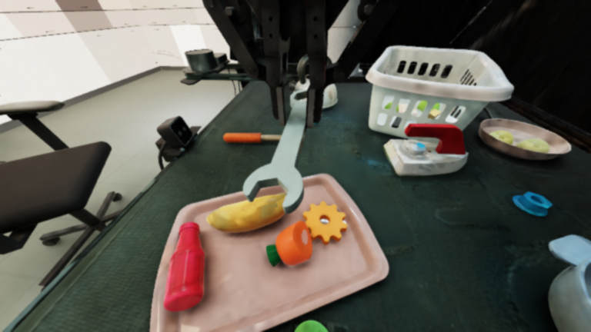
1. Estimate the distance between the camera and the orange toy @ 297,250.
~164 mm
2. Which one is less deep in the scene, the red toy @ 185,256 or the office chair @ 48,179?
the red toy
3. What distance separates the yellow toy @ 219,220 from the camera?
~193 mm
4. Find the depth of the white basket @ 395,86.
~285 mm
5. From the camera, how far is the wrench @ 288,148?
~149 mm
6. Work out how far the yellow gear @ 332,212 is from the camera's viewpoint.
~220 mm
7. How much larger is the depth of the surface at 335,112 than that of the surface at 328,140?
~92 mm
